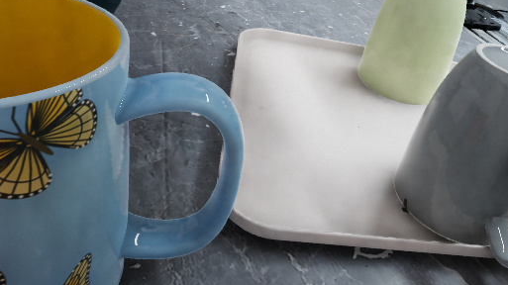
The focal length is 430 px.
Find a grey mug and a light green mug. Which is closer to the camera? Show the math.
Grey mug: pixel (483, 192), depth: about 23.9 cm
Light green mug: pixel (434, 5), depth: about 35.8 cm
Depths: 23.9 < 35.8
Closer to the camera: grey mug
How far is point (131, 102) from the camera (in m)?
0.14
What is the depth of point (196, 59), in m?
0.39
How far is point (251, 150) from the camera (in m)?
0.29
